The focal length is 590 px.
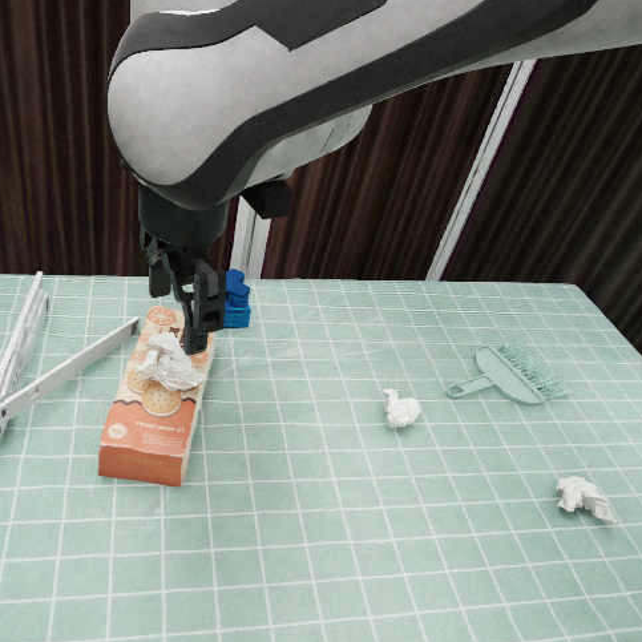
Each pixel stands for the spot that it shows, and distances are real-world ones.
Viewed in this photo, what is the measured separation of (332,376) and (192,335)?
0.290 meters

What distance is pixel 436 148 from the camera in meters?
1.118

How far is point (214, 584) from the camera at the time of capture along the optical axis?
528mm

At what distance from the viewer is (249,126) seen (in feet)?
0.914

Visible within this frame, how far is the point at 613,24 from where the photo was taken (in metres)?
0.230

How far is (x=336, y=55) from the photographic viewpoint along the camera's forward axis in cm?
24.7

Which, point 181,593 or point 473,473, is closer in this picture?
point 181,593

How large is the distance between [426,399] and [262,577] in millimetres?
340

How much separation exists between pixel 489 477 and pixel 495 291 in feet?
1.340

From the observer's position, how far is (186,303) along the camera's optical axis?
1.673 ft

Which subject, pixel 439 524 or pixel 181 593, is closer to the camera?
pixel 181 593

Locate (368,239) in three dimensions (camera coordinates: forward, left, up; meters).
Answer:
(1.163, -0.088, 0.150)

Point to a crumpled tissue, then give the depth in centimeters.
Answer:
(174,366), 61.4 centimeters

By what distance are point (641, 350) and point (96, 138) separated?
3.171ft

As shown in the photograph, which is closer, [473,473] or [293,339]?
[473,473]

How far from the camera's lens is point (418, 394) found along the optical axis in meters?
0.792

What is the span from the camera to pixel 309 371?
77.7 centimetres

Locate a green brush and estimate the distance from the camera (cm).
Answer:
[495,366], 86.4 cm

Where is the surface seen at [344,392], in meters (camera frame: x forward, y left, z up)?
(0.760, -0.028, -0.098)
